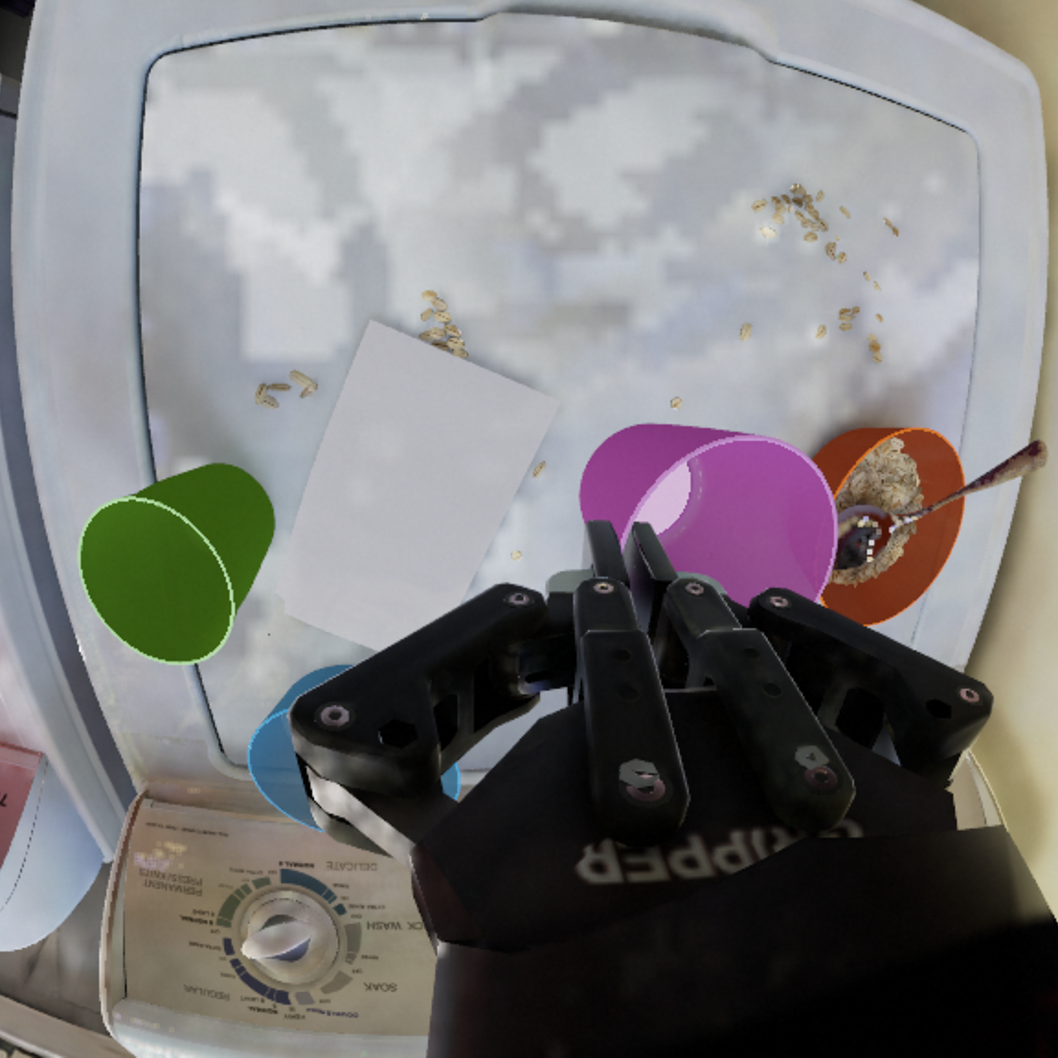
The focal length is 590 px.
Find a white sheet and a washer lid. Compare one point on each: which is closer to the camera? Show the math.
White sheet: pixel (384, 482), depth ≈ 28.8 cm
Washer lid: pixel (610, 164), depth ≈ 25.5 cm
Depths: 25.5 < 28.8
Closer to the camera: washer lid
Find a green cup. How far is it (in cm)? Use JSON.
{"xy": [215, 518], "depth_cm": 21.9}
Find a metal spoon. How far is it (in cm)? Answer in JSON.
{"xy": [858, 524], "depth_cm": 30.9}
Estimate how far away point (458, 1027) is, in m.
0.04
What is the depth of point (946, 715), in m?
0.08
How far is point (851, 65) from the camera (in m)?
0.25
